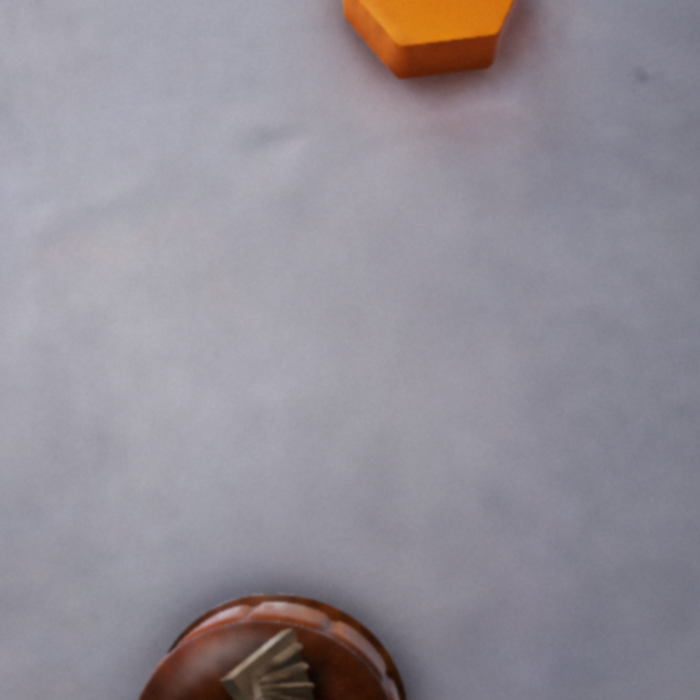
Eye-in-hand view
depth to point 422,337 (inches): 9.5
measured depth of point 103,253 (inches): 9.9
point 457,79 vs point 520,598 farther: point 457,79
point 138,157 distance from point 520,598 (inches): 6.2
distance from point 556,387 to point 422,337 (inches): 1.5
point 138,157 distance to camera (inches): 10.2
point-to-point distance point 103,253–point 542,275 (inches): 4.7
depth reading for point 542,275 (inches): 9.6
